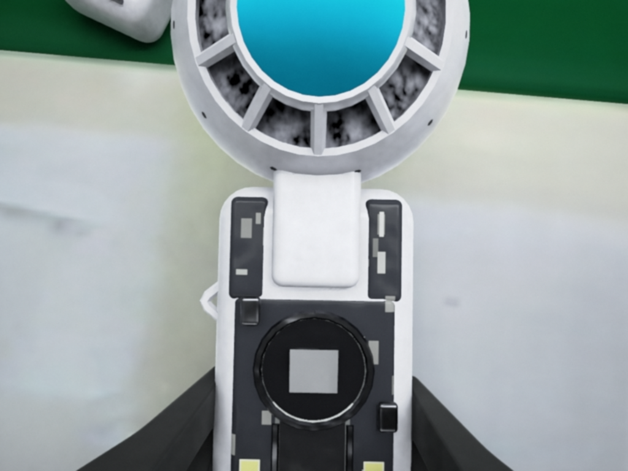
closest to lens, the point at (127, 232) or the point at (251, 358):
the point at (251, 358)
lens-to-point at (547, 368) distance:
5.9 inches
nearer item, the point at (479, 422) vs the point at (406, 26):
the point at (406, 26)
